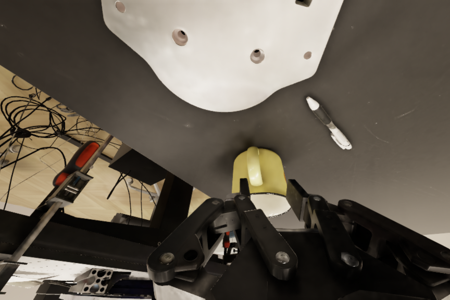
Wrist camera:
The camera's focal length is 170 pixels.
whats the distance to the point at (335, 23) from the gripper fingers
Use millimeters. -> It measures 163 mm.
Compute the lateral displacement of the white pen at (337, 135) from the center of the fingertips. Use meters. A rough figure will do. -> I'd say 0.12 m to the right.
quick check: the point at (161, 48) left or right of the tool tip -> For the point at (161, 48), it's left.
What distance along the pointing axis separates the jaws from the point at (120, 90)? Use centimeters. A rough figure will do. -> 7 cm along the approach axis.
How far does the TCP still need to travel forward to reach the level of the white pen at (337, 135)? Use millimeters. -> The white pen at (337, 135): 87 mm.
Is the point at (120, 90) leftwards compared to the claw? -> yes
